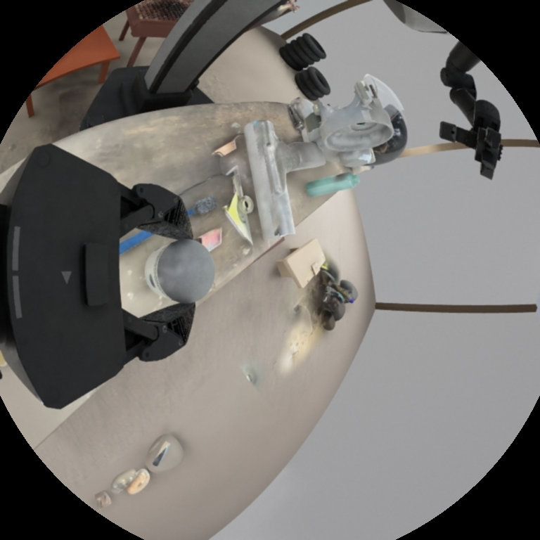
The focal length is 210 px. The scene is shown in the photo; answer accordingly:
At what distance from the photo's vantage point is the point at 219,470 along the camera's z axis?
91.2 cm

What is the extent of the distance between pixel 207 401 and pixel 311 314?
106.7 centimetres

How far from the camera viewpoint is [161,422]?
28.71 inches

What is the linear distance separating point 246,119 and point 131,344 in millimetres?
392

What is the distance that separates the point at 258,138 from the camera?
27.7cm

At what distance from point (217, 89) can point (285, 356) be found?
1967mm

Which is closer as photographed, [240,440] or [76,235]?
[76,235]

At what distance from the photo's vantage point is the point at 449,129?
0.27 metres

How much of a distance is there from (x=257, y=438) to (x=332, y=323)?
1.21 metres

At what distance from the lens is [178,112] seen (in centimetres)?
21.7

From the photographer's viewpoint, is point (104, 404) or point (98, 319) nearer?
point (98, 319)

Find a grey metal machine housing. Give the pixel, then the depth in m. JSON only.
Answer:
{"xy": [268, 152], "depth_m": 0.275}

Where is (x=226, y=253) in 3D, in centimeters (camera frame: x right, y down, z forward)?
(-6.2, -2.3, 28.6)

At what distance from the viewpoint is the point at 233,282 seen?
110.7cm

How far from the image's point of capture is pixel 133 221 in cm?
9.1

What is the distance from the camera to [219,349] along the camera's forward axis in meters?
1.02

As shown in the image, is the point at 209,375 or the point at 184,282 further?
the point at 209,375

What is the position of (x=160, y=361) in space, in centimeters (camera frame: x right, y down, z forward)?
(-50.2, 41.8, 78.5)

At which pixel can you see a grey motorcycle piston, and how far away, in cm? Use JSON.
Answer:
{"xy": [188, 275], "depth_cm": 16.8}
